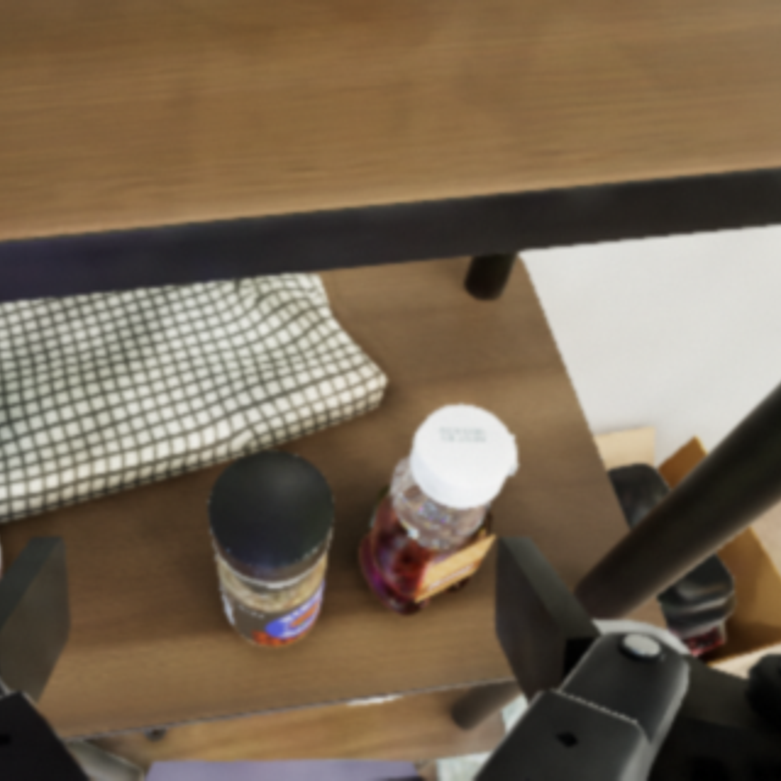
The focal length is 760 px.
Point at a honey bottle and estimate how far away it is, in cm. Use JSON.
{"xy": [452, 540], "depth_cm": 35.3}
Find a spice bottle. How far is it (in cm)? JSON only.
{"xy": [274, 626], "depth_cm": 36.9}
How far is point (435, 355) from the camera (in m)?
0.51
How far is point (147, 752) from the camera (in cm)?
69.9
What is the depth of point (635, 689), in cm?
9.5
